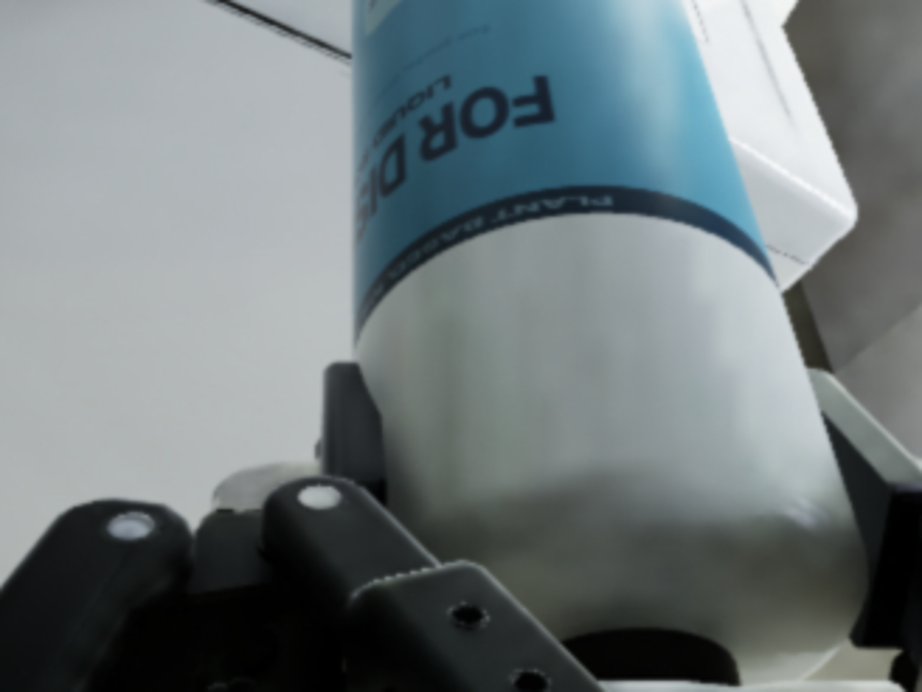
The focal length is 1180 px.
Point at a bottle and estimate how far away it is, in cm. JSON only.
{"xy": [600, 279], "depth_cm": 13.9}
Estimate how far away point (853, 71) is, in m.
1.170
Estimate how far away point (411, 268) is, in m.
0.154
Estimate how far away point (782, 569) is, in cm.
12.7
